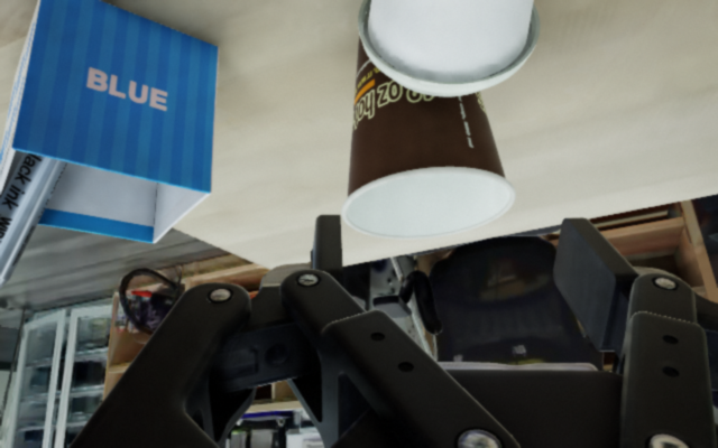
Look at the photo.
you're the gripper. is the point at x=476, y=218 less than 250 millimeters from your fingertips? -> Yes.
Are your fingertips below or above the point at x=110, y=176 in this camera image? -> The fingertips appear below the point at x=110, y=176 in the camera image.
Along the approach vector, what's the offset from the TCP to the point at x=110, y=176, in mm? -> 177 millimeters or so.
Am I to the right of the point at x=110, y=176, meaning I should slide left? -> Yes.
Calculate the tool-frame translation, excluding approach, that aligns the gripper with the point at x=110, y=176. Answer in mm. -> In the gripper's own frame, pointing the fingers straight at the point at x=110, y=176 calls for a shift of 179 millimeters to the left and 42 millimeters down.
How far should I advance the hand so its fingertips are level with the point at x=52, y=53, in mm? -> 116 millimeters ahead.
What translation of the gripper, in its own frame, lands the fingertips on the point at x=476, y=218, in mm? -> You'd move 41 millimeters to the right, 53 millimeters down and 133 millimeters forward.
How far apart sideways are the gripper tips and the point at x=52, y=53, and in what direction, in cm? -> About 16.8 centimeters to the left, I think.
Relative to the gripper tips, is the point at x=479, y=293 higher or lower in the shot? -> The point at x=479, y=293 is lower in the shot.
